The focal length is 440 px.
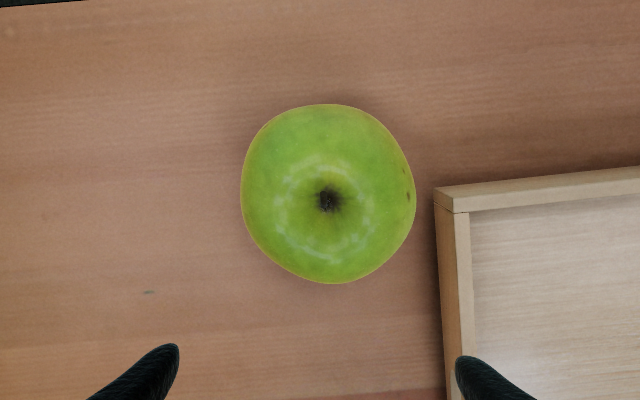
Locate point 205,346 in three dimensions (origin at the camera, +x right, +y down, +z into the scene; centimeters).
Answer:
(-6.6, 8.4, 25.3)

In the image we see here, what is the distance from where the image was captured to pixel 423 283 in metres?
0.25

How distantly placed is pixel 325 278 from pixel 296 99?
10.2cm

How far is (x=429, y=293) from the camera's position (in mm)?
249

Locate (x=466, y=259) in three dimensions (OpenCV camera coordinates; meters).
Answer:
(0.069, 0.028, 0.208)

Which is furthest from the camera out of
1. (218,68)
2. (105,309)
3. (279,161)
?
(105,309)

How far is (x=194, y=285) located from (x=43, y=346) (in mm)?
95

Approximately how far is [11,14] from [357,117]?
18.8 cm

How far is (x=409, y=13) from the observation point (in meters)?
0.23

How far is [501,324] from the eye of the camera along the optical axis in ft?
0.80

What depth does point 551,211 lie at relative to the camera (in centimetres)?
23.5

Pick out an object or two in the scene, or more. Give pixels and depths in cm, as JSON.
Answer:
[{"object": "green apple", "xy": [329, 163], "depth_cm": 16.2}]

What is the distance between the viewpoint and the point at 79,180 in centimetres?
23.7

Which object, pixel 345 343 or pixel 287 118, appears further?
pixel 345 343

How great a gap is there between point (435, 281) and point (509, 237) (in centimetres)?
4.6

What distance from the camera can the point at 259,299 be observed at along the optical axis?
249mm

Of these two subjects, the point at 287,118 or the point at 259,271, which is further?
the point at 259,271

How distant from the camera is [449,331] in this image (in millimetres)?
235
